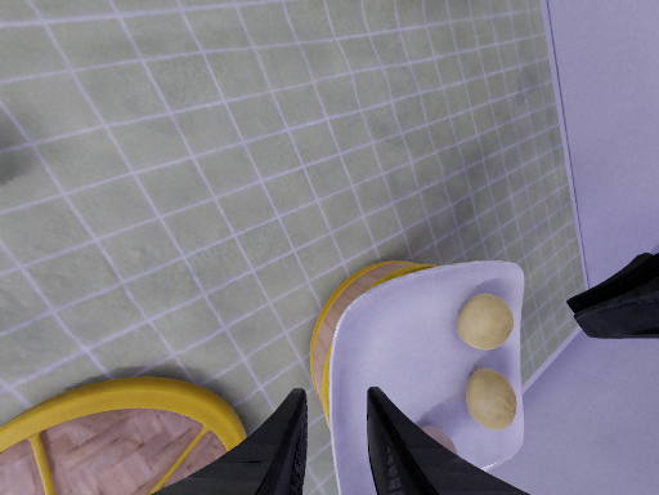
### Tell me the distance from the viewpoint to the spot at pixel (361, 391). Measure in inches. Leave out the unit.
7.1

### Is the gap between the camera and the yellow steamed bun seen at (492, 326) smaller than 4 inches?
No

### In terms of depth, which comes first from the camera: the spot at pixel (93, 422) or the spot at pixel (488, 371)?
spot at pixel (93, 422)

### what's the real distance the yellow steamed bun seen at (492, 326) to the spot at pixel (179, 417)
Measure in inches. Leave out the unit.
11.3

